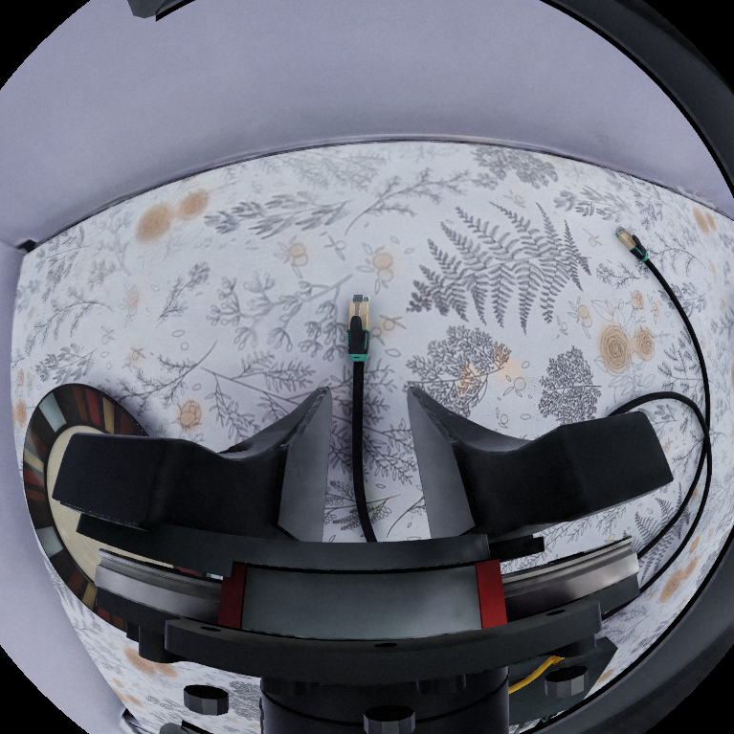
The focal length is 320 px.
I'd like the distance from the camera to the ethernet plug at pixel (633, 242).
About 194 millimetres.
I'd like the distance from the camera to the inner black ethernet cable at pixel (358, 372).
About 188 millimetres.
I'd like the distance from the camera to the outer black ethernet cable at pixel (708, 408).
About 187 millimetres.
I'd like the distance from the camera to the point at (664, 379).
About 195 millimetres.
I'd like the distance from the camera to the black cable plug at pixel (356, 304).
About 183 millimetres.
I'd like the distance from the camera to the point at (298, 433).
About 93 millimetres.
